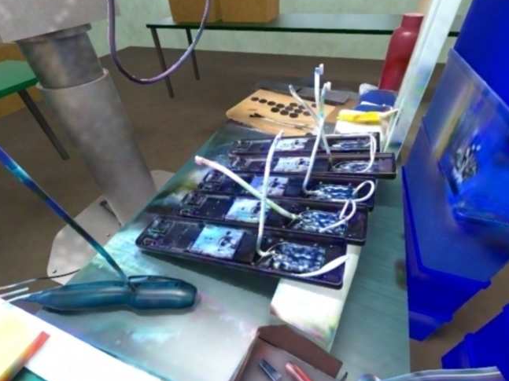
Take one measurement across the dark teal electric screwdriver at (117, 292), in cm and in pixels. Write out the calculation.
Physical size: about 24.5 cm
Opposite edges: (40, 292), (197, 292)
Apparent size = 197 - 40 = 157 px
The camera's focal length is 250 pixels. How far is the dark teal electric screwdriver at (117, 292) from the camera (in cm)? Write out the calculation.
Depth = focal length * physical size / apparent size = 250 * 24.5 / 157 = 39.0 cm
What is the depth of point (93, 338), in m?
0.36
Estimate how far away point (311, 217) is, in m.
0.43
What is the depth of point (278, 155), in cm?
61.0
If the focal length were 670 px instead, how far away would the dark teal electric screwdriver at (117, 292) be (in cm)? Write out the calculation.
Depth = focal length * physical size / apparent size = 670 * 24.5 / 157 = 104.6 cm
